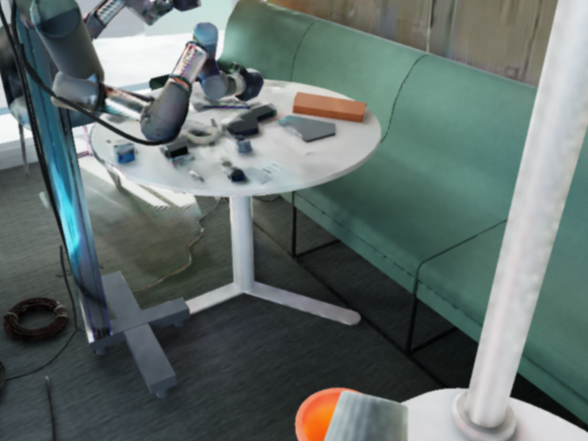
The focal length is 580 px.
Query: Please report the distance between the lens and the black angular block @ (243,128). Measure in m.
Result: 1.929 meters
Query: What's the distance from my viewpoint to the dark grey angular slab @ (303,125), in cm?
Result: 199.6 centimeters
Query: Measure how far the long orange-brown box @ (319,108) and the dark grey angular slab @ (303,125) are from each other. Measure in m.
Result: 0.129 meters
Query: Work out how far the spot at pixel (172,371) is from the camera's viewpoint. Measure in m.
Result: 1.908 meters
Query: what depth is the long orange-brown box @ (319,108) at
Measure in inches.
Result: 82.0 inches
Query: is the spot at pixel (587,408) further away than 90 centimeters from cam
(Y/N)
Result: Y
